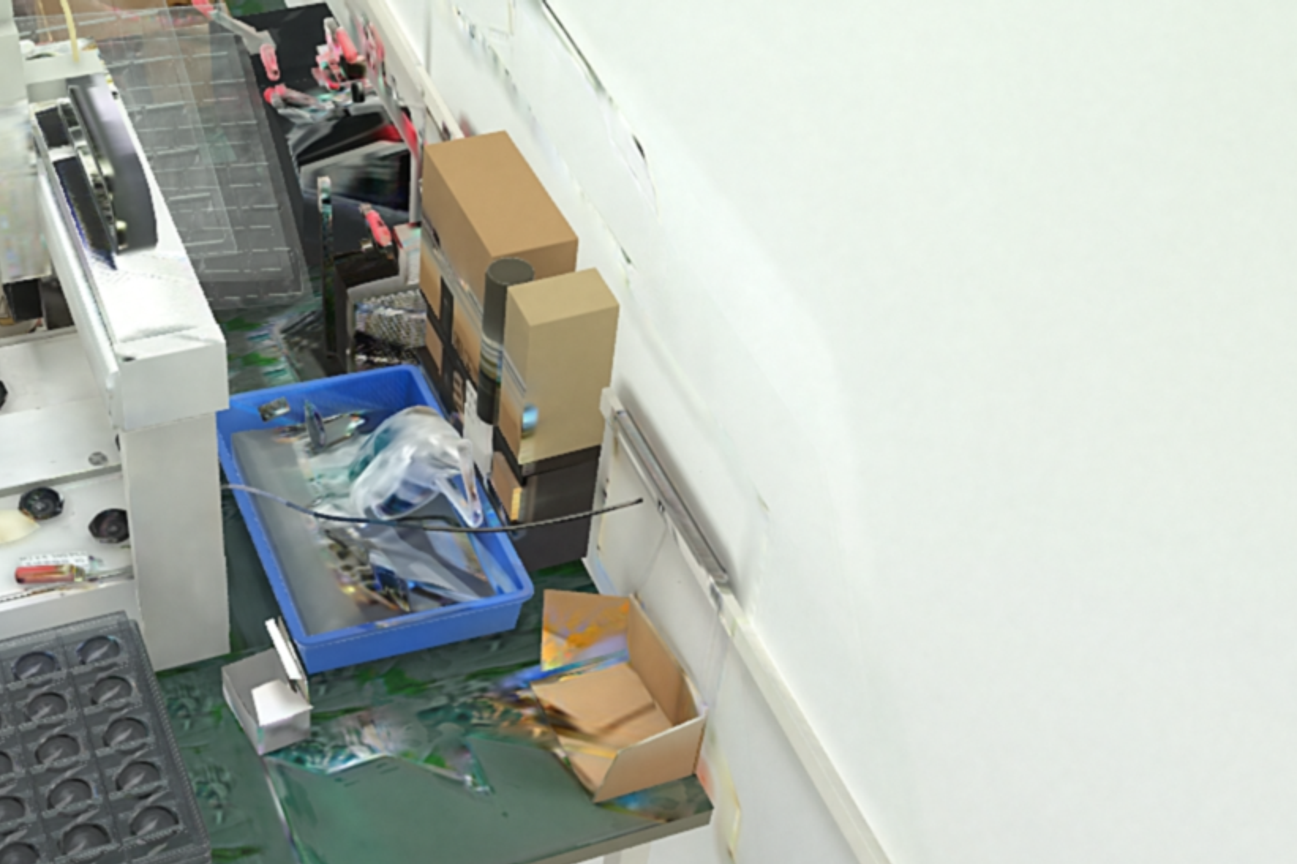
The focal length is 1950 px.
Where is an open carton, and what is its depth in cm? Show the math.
Pixel: (651, 730)
Edges: (564, 591), (664, 783)
Size in the image = √((664 - 564)² + (783 - 591)²) = 216 px
Physical size ≈ 25.8 cm
Depth = focal length · physical size / size in the image = 1950 · 25.8 / 216 = 232.9 cm
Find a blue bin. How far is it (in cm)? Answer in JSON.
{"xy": [359, 637], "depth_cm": 225.2}
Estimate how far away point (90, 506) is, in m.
2.272
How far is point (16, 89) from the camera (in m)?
2.075
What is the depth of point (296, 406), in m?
2.543
